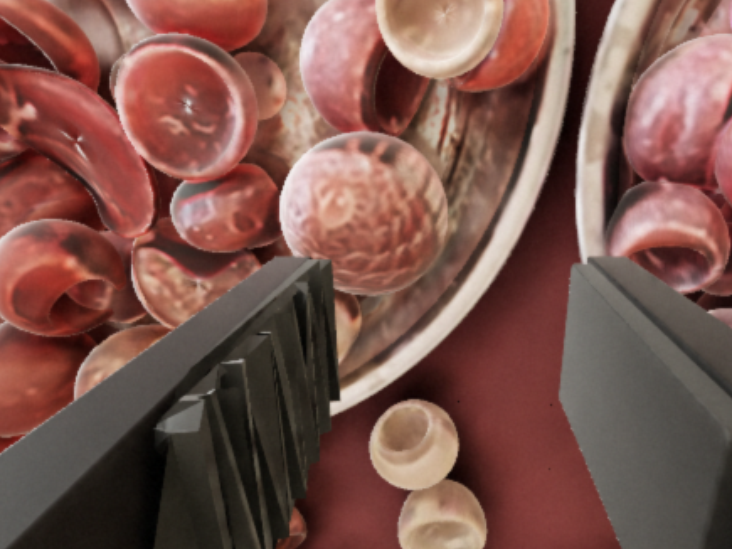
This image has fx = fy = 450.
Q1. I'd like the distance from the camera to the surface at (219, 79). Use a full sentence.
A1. From the lens, the surface at (219, 79) is about 138 millimeters away.

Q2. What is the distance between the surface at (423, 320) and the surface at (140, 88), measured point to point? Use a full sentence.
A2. The distance from the surface at (423, 320) to the surface at (140, 88) is 108 millimeters.

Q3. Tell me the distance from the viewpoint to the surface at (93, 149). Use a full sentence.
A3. The surface at (93, 149) is at a depth of 154 millimeters.

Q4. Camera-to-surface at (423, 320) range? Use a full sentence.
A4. The surface at (423, 320) appears at a camera distance of 144 millimeters.

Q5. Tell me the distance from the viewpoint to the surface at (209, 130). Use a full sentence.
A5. The camera sees the surface at (209, 130) at a depth of 146 millimeters.

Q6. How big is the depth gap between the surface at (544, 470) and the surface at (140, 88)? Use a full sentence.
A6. How much farther the surface at (544, 470) is than the surface at (140, 88) from the camera: 22 millimeters.

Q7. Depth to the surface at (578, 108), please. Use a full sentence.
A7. In camera coordinates, the surface at (578, 108) has a depth of 147 millimeters.

